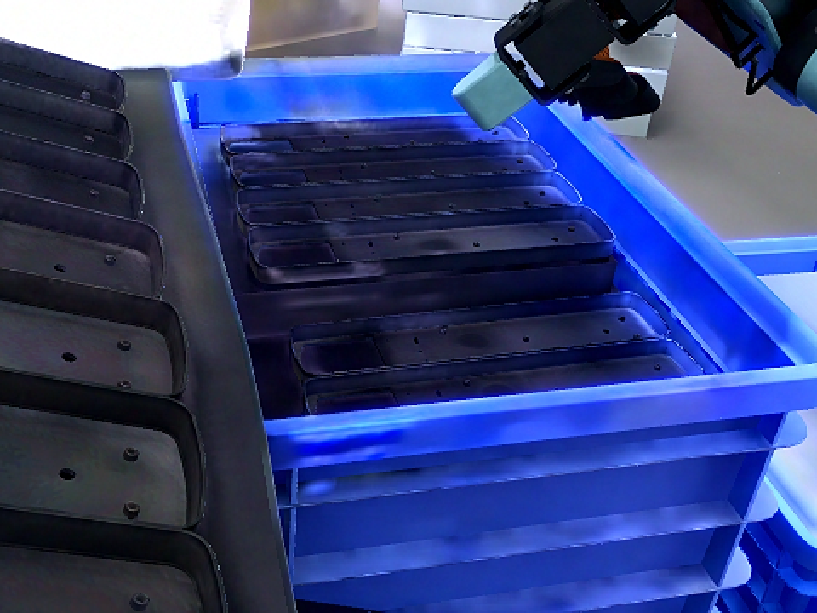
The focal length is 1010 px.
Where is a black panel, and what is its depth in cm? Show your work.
Location: (550, 326)
Edge pixels: (289, 356), (654, 309)
Size in the image = sqrt((654 - 289)^2 + (356 - 309)^2) = 368 px
Real size: about 35.0 cm
Distance = focal length * real size / size in the image = 1010 * 35.0 / 368 = 96.1 cm
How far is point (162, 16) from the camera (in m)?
0.757
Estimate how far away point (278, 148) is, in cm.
110.8
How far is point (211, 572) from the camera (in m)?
0.345
